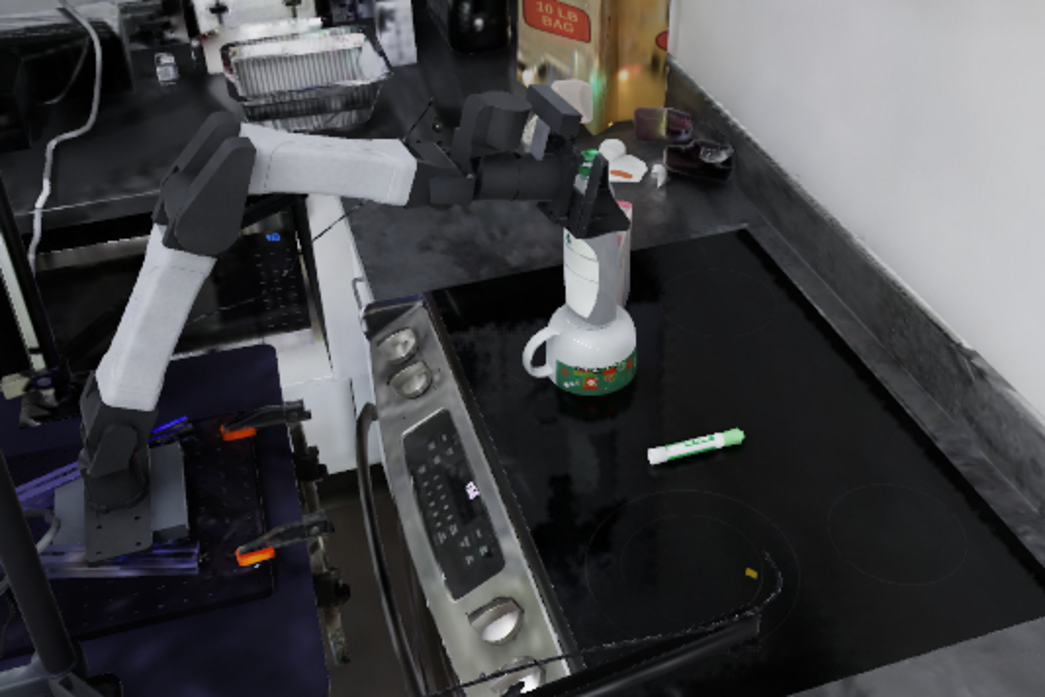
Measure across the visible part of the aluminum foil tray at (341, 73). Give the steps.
Actual size ≈ 29.7 cm
Opposite edges: (228, 92), (393, 69)
Size in the image = √((393 - 228)² + (92 - 69)²) = 167 px
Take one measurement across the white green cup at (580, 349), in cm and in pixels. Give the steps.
Actual size ≈ 14.4 cm
Opposite edges: (524, 347), (635, 351)
Size in the image = √((635 - 524)² + (351 - 347)²) = 111 px
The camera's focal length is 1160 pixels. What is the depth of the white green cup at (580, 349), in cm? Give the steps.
Depth = focal length × actual size / size in the image = 1160 × 14.4 / 111 = 150.5 cm
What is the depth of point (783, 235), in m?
1.812
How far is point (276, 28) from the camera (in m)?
2.356
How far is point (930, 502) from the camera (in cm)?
133.7
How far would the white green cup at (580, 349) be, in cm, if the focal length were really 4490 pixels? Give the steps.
Depth = focal length × actual size / size in the image = 4490 × 14.4 / 111 = 582.5 cm
